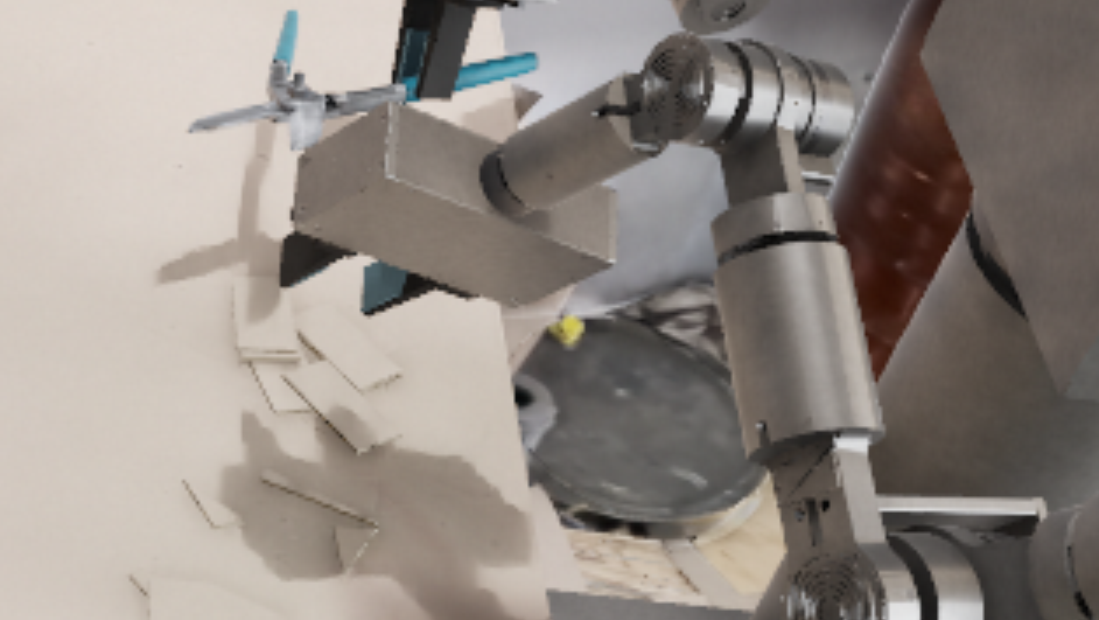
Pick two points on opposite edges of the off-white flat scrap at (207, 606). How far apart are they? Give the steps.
True size ~ 6.7 cm
Opposite edges: (147, 602), (272, 612)
Size in pixels = sqrt((272 - 147)**2 + (612 - 602)**2) = 125 px
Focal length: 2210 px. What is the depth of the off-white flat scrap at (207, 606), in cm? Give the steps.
Depth = focal length * true size / size in pixels = 2210 * 6.7 / 125 = 118.5 cm
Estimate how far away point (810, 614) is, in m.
0.979
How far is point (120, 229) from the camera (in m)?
1.406
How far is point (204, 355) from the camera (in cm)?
133.4
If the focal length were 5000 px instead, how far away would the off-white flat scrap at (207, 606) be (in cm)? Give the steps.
Depth = focal length * true size / size in pixels = 5000 * 6.7 / 125 = 268.0 cm
